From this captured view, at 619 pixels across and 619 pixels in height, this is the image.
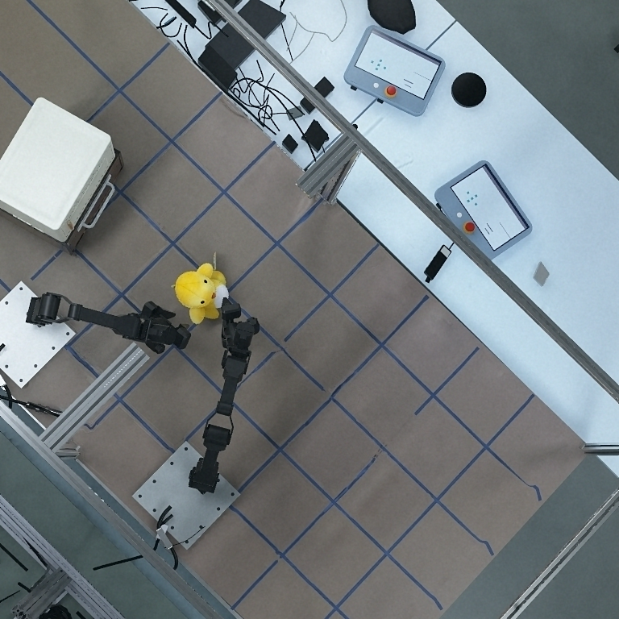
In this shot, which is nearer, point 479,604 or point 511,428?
point 511,428

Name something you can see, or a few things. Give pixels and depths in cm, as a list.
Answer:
- dark brown drawer box (68, 247): 443.9 cm
- yellow plush toy (209, 291): 438.4 cm
- white box (35, 165): 414.4 cm

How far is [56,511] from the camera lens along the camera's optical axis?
15.663 ft

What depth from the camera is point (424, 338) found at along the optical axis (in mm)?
4638

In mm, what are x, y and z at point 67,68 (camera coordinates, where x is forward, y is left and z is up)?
(4630, 801, 796)

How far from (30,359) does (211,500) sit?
2.428 feet

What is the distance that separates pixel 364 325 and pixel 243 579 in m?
0.914

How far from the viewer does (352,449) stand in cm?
458.0

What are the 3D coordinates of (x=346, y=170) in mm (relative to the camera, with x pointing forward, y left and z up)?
(4114, -108, 409)

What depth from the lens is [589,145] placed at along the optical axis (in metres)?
5.543

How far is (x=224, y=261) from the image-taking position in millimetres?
4608

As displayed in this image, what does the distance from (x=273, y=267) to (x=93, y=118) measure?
76.9 cm

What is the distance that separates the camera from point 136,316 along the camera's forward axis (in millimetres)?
4220

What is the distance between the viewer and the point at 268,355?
4588 mm

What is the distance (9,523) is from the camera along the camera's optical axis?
15.517 ft

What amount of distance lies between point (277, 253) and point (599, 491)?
66.96 inches

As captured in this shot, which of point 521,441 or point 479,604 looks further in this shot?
point 479,604
